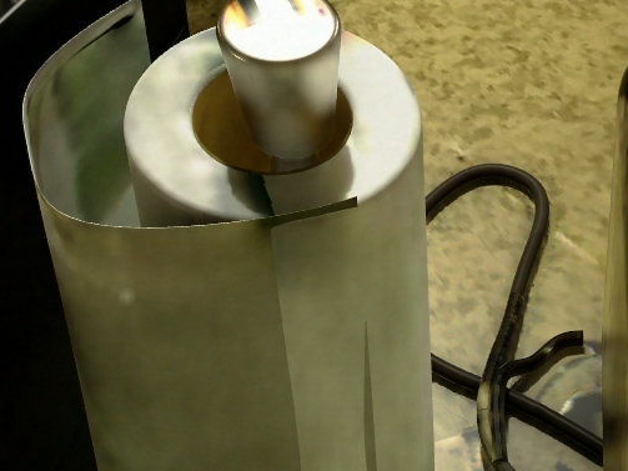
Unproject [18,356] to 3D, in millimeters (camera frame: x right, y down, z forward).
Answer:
(-95, 39, 715)

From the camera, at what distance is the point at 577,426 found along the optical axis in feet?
2.975

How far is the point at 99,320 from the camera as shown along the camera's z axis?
62.0cm

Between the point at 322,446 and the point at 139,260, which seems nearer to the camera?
the point at 139,260

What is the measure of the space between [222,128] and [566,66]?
45.5 centimetres

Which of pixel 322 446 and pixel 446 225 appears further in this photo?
pixel 446 225

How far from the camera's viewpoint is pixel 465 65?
3.514ft

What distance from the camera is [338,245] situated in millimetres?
598

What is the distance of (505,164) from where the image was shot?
1015 mm

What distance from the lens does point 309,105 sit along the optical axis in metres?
0.599

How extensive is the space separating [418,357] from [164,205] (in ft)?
0.335

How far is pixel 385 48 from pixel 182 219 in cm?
49.6

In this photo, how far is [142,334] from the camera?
0.619m

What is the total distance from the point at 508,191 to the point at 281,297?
0.415 meters

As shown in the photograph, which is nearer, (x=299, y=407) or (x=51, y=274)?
(x=299, y=407)

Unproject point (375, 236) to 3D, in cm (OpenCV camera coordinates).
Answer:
(1.7, 0.0, 60.4)

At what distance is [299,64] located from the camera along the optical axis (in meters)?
0.586
